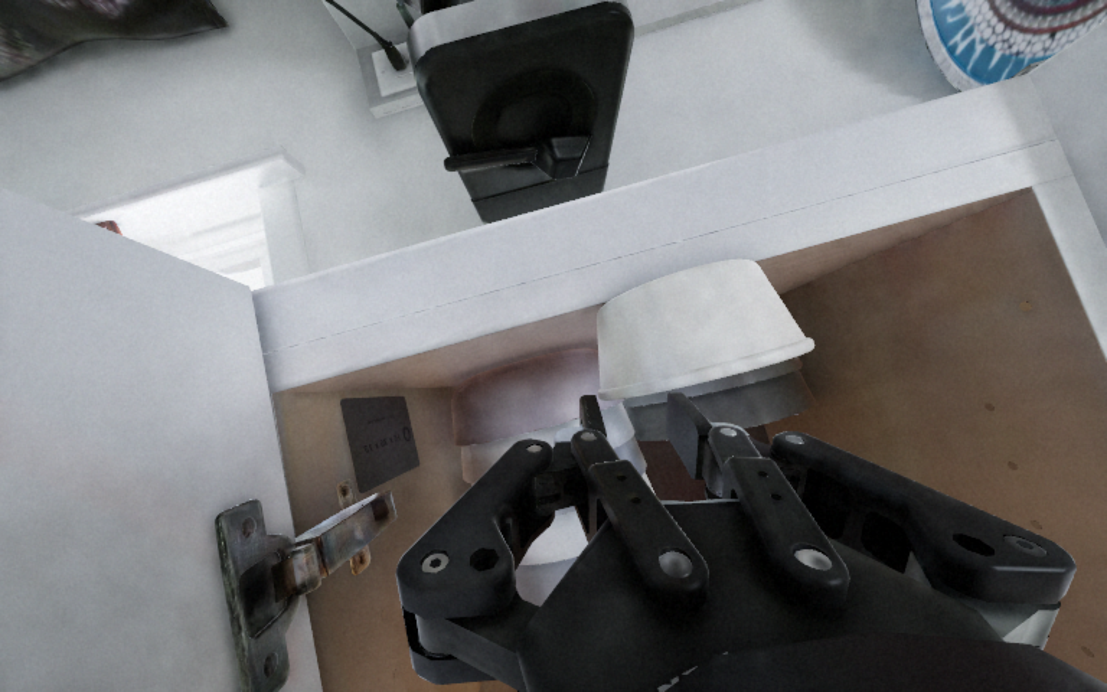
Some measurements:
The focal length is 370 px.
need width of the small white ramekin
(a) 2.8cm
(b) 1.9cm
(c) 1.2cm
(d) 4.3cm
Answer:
d
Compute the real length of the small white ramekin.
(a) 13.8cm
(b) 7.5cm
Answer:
b
